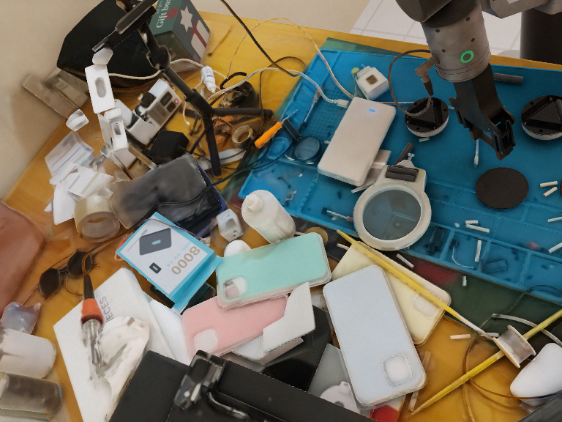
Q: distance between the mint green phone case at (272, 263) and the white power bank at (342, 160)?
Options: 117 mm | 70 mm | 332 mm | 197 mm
197 mm
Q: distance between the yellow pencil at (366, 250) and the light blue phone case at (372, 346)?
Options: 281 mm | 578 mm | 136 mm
136 mm
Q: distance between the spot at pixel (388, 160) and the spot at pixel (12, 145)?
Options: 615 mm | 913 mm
913 mm
